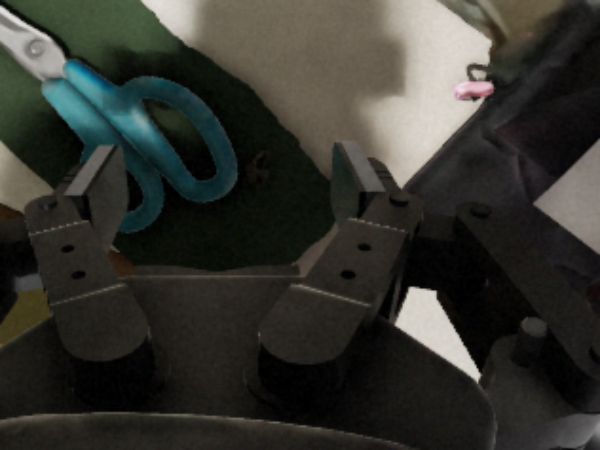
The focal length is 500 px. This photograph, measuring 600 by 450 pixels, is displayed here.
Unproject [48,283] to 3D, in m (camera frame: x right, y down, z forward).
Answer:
(-0.040, 0.010, 0.073)

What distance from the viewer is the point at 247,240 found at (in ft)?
0.91

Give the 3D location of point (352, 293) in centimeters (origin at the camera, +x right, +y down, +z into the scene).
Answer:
(0.8, 1.0, 7.7)

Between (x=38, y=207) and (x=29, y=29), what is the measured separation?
0.14 meters

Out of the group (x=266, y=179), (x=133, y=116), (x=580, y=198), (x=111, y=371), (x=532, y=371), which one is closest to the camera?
(x=111, y=371)

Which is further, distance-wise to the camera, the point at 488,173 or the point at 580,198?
the point at 488,173

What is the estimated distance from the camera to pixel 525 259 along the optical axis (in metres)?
0.10

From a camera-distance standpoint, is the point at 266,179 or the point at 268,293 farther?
the point at 266,179

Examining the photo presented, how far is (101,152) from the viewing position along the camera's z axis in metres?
0.14

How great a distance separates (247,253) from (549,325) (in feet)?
0.70

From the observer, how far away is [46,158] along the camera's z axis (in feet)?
0.79

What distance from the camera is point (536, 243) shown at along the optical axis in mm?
238

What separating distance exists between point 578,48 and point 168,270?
0.25m

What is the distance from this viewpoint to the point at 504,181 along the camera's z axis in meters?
0.26

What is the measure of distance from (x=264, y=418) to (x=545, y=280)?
0.06 meters

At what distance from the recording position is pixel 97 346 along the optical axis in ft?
0.20

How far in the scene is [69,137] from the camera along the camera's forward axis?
23.6cm
